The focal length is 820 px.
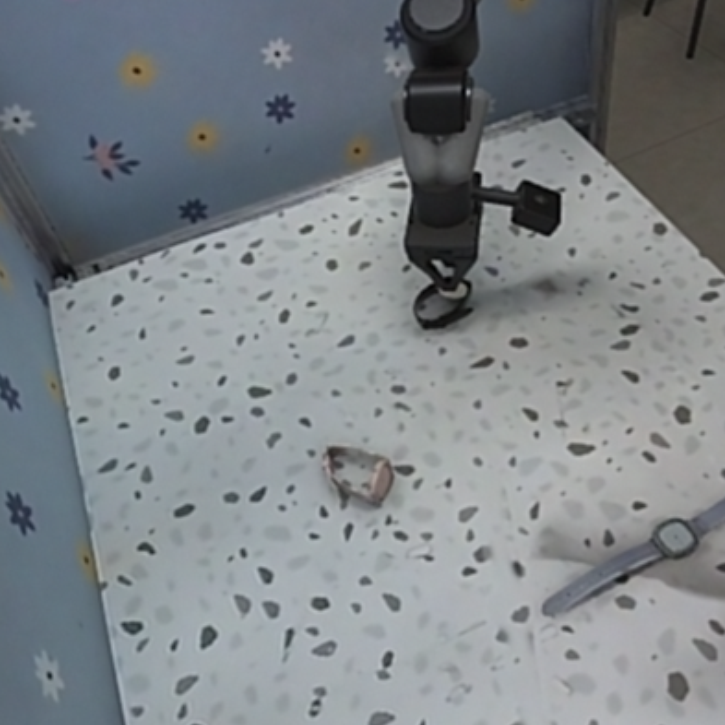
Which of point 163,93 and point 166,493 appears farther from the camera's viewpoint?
point 163,93

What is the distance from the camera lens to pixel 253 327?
90.0cm

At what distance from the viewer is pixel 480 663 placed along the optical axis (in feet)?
2.07

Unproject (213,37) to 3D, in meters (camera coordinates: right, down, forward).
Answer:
(-0.170, -0.371, 0.934)

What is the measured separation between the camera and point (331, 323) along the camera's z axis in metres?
0.89

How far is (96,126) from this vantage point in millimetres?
959

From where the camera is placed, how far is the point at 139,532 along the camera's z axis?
2.474 feet

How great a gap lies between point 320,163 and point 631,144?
135.4cm

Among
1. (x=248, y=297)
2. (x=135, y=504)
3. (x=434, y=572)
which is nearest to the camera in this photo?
(x=434, y=572)

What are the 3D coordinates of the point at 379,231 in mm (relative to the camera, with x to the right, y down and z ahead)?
(20, -156, 971)

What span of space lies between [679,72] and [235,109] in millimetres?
1798

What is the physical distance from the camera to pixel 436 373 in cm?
82.0

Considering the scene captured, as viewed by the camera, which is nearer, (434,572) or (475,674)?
(475,674)

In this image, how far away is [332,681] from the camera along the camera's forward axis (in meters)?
0.64

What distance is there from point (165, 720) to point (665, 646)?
391 mm

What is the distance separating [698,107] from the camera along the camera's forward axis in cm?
222.6

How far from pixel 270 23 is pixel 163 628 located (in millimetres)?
670
